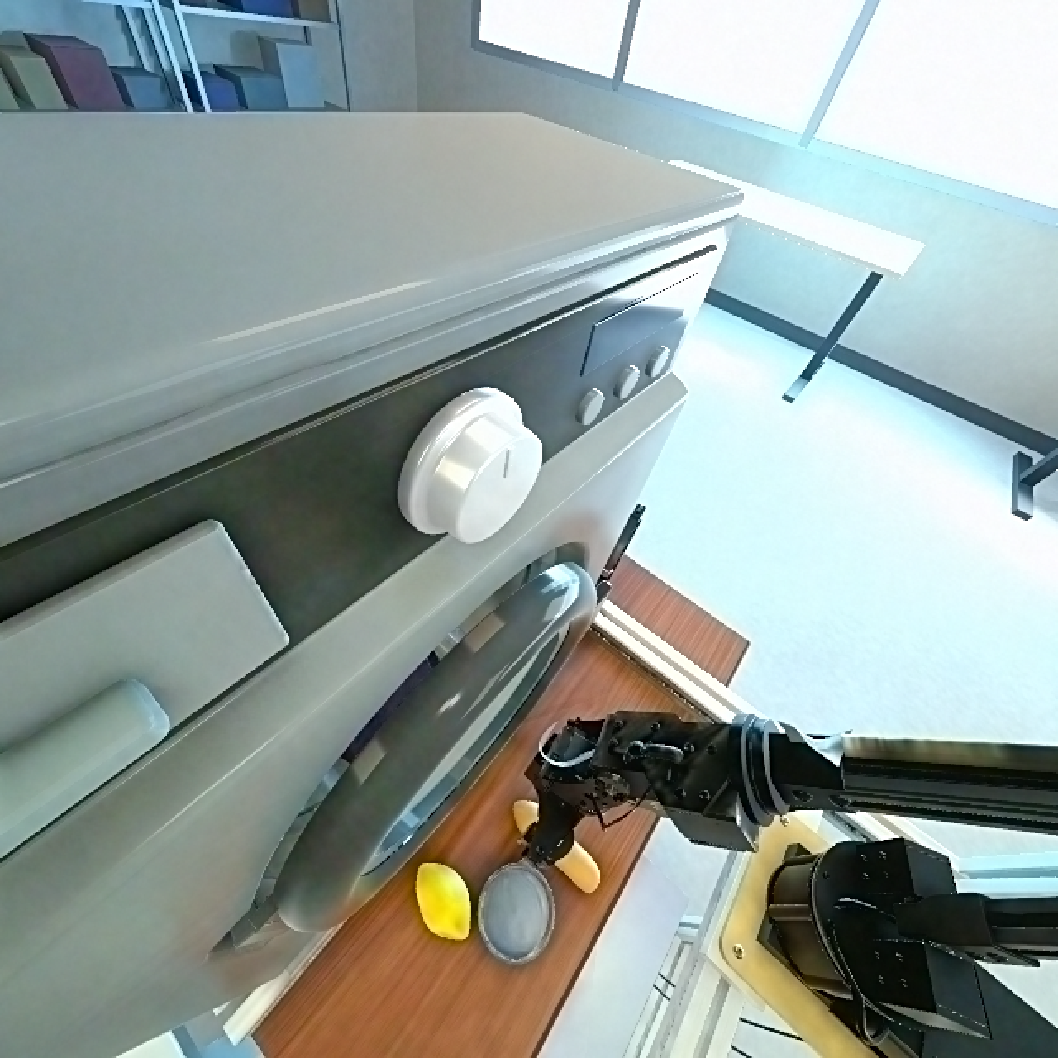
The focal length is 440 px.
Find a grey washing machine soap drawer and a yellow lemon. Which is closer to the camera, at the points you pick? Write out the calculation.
Grey washing machine soap drawer: at (162, 620), depth: about 8.4 cm
Yellow lemon: at (450, 910), depth: about 36.6 cm
Comparison: 8.4 < 36.6
Closer to the camera: grey washing machine soap drawer
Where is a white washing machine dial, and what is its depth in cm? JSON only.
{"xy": [496, 463], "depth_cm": 12.1}
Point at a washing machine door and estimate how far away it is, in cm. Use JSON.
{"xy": [475, 703], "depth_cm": 18.7}
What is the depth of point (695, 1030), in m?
0.34
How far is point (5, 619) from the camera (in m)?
0.07
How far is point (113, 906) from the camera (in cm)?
10.7
